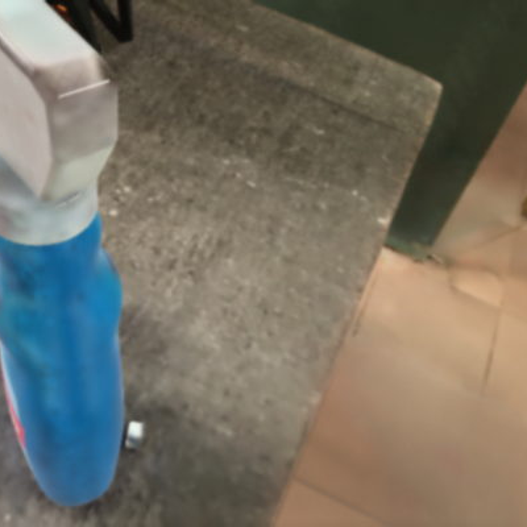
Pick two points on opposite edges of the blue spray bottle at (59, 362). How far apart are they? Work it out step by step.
Actual span ≈ 5.1 cm
Endpoints: (2, 371), (119, 353)
Span in the image = √((119 − 2)² + (371 − 353)²) = 118 px
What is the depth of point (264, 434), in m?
0.383
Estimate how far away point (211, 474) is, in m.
0.362
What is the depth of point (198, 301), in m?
0.430
